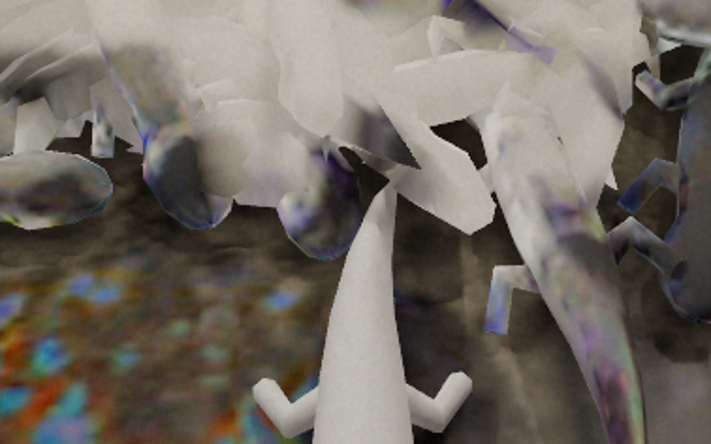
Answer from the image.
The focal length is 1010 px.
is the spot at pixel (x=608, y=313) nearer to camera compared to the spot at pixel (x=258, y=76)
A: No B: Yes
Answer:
B
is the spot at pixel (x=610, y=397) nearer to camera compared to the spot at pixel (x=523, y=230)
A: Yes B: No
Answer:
A
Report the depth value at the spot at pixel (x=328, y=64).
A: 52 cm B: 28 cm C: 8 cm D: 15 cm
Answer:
D
